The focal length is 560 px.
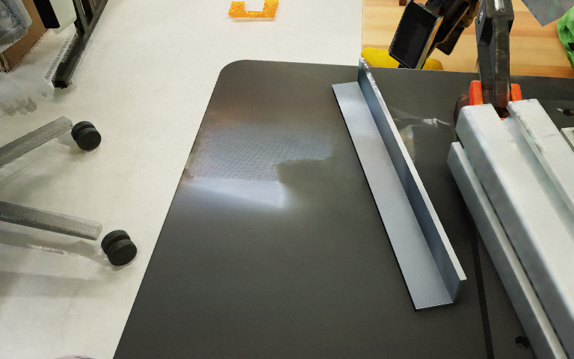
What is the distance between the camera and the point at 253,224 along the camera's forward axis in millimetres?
293

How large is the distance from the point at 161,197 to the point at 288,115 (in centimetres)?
99.7

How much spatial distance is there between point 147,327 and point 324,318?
0.080 m

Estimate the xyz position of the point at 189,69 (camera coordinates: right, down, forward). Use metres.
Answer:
(-0.284, -0.319, 1.640)

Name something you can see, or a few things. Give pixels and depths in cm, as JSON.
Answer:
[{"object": "angle bar", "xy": [394, 191], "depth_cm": 30.1}]

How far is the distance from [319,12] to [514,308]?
5.596 ft

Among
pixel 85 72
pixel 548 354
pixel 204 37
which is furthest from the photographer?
pixel 204 37

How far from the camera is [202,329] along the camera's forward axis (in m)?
0.252

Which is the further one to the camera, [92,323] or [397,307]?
[92,323]

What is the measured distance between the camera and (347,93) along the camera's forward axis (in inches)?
14.18

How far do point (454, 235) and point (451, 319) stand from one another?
4.8cm

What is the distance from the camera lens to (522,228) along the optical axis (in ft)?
0.742

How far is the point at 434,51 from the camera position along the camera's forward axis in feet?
2.256

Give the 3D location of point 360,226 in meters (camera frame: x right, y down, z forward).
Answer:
(0.038, 0.024, 0.290)

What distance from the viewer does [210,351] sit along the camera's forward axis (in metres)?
0.244

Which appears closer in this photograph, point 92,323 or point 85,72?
point 92,323

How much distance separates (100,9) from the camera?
1.854 metres

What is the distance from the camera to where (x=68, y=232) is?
109.6 centimetres
